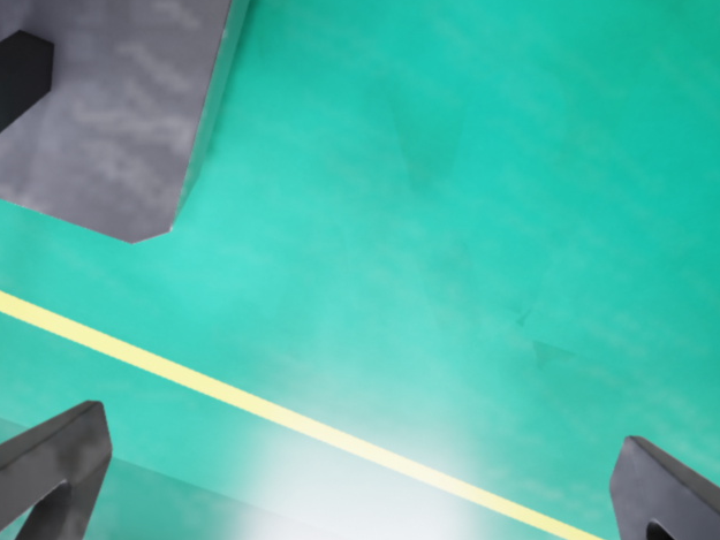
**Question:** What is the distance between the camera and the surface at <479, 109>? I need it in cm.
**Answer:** About 114.1 cm

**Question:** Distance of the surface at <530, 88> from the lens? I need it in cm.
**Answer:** About 110.8 cm

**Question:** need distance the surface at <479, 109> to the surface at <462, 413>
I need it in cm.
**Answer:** About 101.9 cm

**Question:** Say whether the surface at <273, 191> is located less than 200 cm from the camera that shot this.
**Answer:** Yep

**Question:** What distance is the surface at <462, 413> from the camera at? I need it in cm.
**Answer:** About 179.1 cm

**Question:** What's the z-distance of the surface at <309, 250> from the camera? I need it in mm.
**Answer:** About 1397 mm

